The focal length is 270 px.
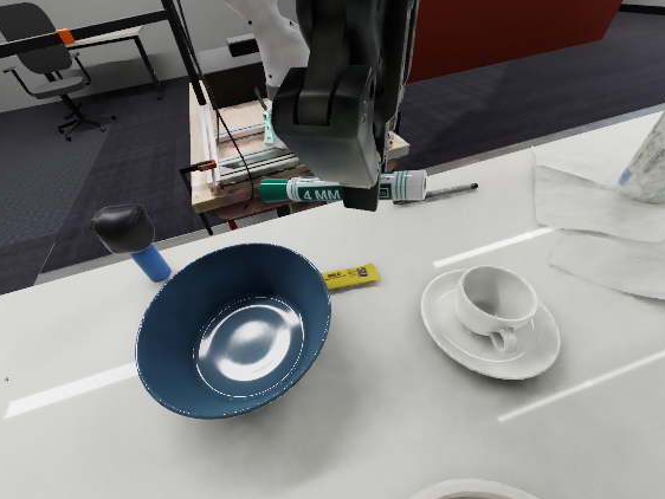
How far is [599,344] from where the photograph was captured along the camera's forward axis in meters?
0.287

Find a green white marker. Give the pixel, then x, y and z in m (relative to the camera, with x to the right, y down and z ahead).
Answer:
(389, 189), at (0.032, -0.035, 0.169)

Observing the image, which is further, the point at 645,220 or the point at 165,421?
the point at 645,220

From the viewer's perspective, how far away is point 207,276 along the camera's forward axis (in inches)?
11.72

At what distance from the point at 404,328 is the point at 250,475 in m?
0.194

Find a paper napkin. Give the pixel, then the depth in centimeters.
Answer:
(554, 194), 44.4 centimeters

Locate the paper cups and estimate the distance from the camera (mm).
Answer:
(663, 150), 385 mm

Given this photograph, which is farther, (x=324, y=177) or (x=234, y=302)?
(x=234, y=302)

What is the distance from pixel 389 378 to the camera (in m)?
0.265

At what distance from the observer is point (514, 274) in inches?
10.84

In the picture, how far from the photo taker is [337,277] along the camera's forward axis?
1.114ft

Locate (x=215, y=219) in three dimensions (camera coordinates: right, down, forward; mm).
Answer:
(-808, -193, 1787)

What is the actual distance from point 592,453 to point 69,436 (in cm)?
44.3

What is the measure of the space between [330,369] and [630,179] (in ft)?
1.602

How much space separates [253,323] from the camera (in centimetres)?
30.2

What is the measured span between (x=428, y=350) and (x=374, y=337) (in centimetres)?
5.4

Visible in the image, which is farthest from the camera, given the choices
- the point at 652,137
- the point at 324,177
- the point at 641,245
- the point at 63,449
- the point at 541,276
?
the point at 652,137

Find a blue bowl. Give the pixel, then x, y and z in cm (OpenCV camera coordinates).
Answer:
(276, 319), at (-6.8, 8.2, 30.4)

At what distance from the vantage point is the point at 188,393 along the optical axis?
0.226 meters

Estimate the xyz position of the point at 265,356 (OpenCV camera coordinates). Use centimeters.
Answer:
(-7.3, 11.2, 27.6)

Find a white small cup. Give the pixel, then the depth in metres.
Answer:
(482,286), 0.298 metres

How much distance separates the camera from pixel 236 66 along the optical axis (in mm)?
1046
